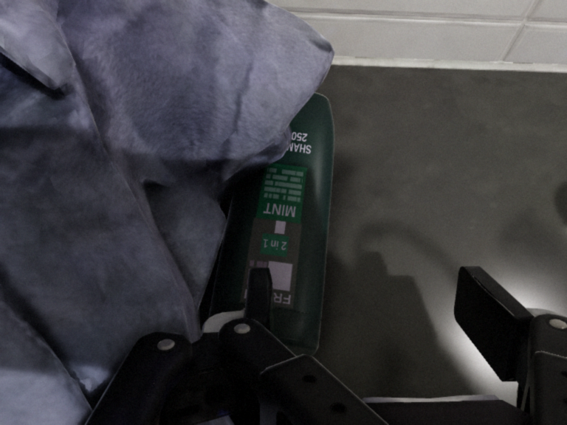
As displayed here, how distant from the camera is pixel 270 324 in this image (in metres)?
0.124

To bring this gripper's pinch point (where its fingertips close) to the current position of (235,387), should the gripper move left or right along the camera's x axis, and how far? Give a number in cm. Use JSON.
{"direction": "left", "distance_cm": 4.1}

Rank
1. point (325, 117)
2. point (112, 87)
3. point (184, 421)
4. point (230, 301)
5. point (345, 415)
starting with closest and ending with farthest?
1. point (345, 415)
2. point (184, 421)
3. point (112, 87)
4. point (230, 301)
5. point (325, 117)

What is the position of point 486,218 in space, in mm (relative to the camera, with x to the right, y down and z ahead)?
(108, 3, 236)

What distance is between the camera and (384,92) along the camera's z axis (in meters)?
0.277

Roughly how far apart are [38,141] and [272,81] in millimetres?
87

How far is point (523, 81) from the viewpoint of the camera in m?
0.288

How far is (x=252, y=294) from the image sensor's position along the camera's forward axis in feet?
0.446

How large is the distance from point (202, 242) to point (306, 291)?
48mm

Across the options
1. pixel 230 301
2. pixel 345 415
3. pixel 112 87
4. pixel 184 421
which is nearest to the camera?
pixel 345 415

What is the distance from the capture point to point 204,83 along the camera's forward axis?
15.8 centimetres

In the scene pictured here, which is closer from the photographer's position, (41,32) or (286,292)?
(41,32)

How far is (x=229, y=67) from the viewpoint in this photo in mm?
160

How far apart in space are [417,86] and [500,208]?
0.094 metres

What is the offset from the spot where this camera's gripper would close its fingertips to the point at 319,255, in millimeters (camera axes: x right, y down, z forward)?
(-13, -7, 28)

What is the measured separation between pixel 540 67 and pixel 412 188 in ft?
0.449

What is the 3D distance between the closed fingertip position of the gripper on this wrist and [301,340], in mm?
34

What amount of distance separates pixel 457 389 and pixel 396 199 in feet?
0.319

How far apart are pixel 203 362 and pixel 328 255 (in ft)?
0.399

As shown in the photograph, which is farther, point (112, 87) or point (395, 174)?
point (395, 174)

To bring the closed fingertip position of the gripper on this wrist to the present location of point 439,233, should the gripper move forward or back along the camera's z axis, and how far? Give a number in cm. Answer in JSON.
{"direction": "forward", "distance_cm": 6.3}

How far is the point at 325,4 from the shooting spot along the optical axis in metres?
0.254

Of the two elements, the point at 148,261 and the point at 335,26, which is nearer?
the point at 148,261

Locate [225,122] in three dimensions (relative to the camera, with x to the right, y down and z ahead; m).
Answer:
(-0.022, -0.034, 0.168)

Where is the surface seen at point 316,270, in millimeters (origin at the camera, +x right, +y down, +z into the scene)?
(14, 25, 192)

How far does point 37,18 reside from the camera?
90 millimetres

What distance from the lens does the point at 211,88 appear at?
0.160 metres
